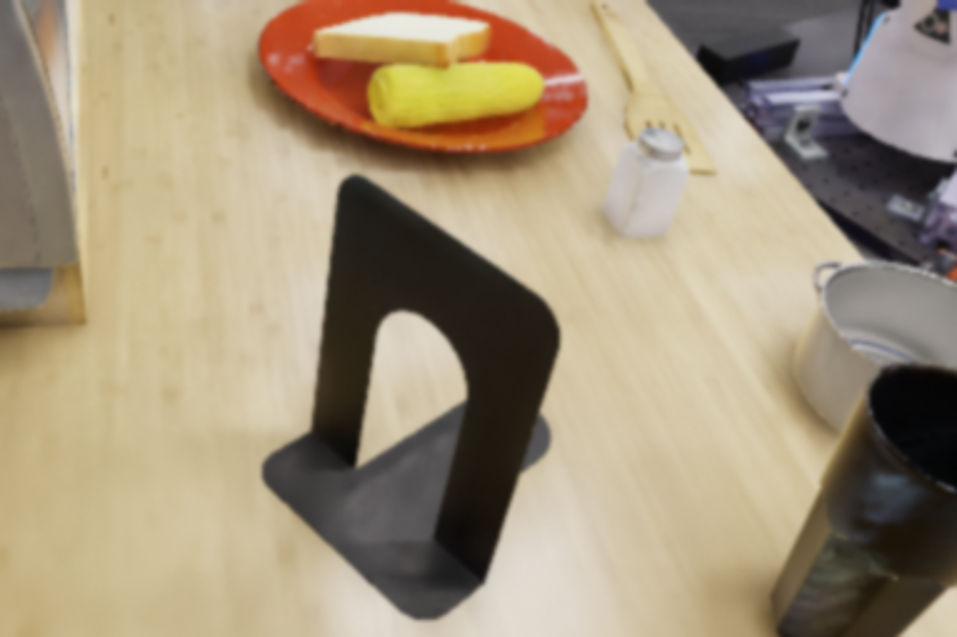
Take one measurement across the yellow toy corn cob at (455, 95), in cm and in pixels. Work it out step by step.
True size: about 4.1 cm
Edge pixels: (454, 62), (457, 119)
Size in pixels = sqrt((457 - 454)^2 + (119 - 62)^2) = 57 px
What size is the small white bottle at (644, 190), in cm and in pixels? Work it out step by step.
True size: about 7.4 cm
Edge pixels: (629, 237), (665, 130)
Size in pixels = sqrt((665 - 629)^2 + (237 - 130)^2) = 113 px
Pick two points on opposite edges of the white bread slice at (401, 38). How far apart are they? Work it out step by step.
True size: about 13.2 cm
Edge pixels: (314, 29), (486, 47)
Size in pixels = sqrt((486 - 314)^2 + (47 - 29)^2) = 173 px
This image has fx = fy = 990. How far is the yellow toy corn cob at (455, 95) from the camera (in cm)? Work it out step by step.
Depth = focal length * true size / size in pixels = 990 * 4.1 / 57 = 71.2 cm
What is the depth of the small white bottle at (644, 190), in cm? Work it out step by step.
Depth = focal length * true size / size in pixels = 990 * 7.4 / 113 = 64.8 cm
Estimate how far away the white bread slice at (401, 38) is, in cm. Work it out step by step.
Depth = focal length * true size / size in pixels = 990 * 13.2 / 173 = 75.5 cm
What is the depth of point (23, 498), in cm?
43.9
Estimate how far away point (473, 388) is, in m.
0.397
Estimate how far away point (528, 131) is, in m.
0.730
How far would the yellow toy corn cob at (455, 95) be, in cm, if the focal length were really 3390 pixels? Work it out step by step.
Depth = focal length * true size / size in pixels = 3390 * 4.1 / 57 = 243.8 cm
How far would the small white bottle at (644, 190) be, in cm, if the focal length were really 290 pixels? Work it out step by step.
Depth = focal length * true size / size in pixels = 290 * 7.4 / 113 = 19.0 cm
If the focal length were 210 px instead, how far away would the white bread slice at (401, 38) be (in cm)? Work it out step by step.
Depth = focal length * true size / size in pixels = 210 * 13.2 / 173 = 16.0 cm
